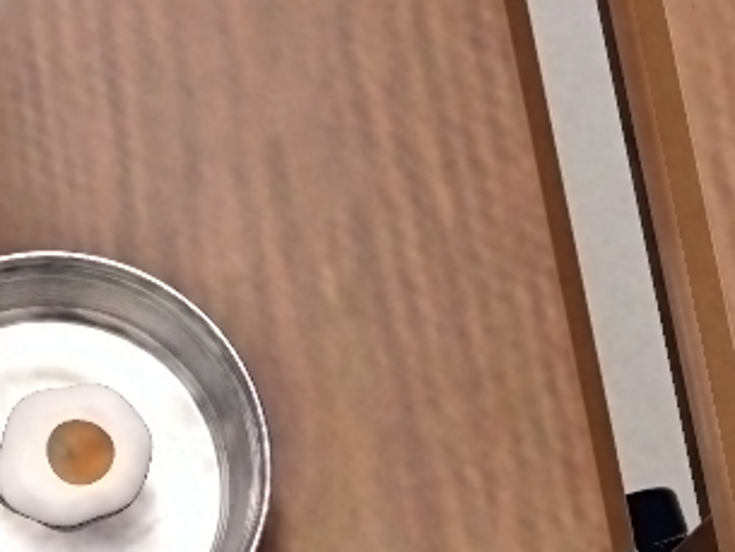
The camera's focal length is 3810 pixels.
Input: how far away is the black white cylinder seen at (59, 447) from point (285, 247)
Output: Approx. 3.5 inches.
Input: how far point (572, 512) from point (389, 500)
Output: Approx. 1.7 inches.
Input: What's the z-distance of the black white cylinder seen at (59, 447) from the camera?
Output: Approx. 34.0 inches.
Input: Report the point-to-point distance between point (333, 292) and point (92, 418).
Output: Approx. 3.2 inches.
